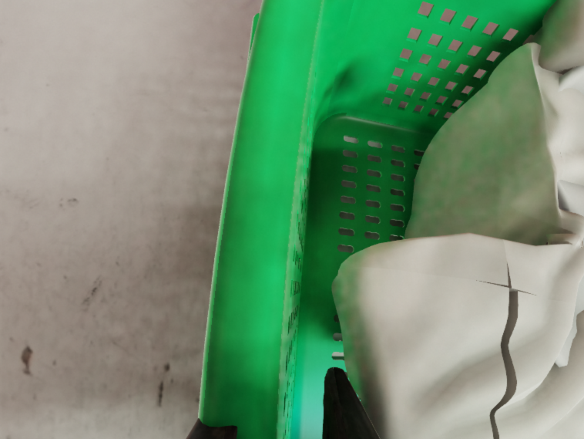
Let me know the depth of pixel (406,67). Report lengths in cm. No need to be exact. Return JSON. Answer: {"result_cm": 18}
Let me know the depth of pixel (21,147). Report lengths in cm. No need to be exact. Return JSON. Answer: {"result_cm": 17}
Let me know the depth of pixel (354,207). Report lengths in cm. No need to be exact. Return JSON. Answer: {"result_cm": 20}
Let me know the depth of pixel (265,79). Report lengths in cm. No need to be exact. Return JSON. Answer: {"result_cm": 9}
